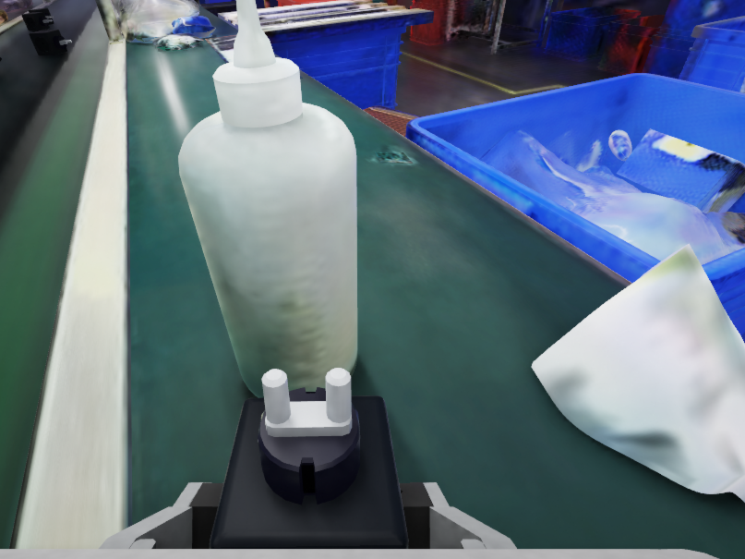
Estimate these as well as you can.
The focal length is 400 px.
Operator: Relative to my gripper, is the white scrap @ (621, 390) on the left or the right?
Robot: Going by the photo, right.
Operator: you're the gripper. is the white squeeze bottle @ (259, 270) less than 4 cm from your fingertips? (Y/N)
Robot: N
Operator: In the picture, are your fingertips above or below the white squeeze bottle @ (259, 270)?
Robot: The fingertips appear below the white squeeze bottle @ (259, 270) in the picture.
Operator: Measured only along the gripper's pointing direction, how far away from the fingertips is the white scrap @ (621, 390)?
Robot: Around 2 in forward.
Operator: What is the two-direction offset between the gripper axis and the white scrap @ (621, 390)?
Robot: Go 6 in right and 1 in up.
